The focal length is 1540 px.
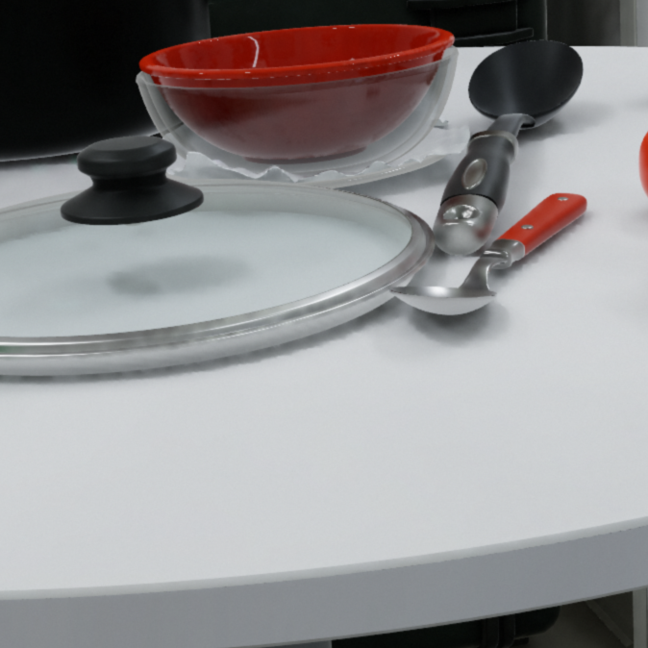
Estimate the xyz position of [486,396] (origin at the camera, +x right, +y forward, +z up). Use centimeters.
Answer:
(5.2, 48.9, -2.3)

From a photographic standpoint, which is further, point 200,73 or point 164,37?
point 164,37

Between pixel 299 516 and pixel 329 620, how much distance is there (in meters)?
0.04

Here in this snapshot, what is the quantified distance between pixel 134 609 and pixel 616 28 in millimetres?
1228

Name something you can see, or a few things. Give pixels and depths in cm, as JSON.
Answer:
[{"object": "black cooking utensil", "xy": [525, 72], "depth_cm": 93.2}, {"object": "metal spoon", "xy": [532, 232], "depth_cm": 63.8}]

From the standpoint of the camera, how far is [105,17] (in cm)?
88.6

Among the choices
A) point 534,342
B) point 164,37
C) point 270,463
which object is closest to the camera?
point 270,463

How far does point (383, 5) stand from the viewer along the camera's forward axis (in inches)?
55.18

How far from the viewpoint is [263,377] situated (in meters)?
0.52

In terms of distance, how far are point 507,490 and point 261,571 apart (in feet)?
0.25

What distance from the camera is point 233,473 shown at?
1.465ft

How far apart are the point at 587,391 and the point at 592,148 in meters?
0.36

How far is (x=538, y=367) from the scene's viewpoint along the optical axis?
511mm

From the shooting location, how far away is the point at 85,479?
0.45 metres

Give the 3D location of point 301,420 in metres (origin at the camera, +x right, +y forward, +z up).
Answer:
(-0.007, 0.482, -0.030)

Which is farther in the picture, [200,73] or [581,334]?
[200,73]

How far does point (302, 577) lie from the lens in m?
0.39

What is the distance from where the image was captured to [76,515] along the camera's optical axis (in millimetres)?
427
